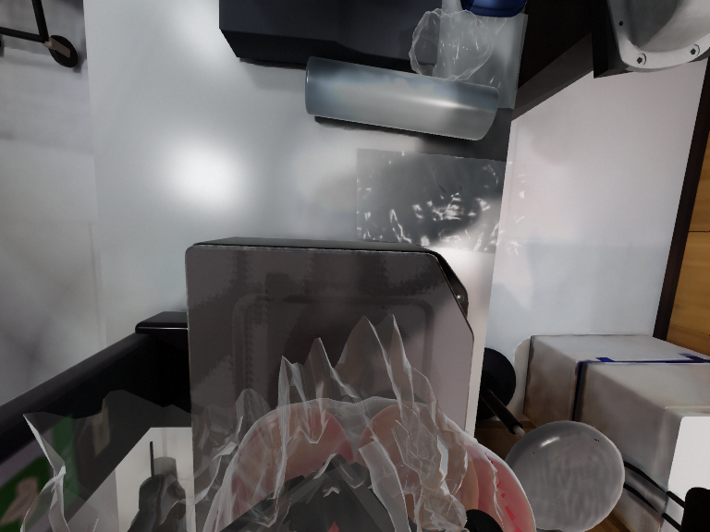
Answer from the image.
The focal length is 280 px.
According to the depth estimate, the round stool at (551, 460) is 30.9 in from the camera.
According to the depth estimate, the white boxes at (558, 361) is 45.6 in from the camera.
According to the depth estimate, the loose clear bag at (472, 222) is 16.6 in from the camera.
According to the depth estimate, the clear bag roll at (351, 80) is 13.1 in from the camera.
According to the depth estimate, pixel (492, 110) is 13.6 in from the camera.
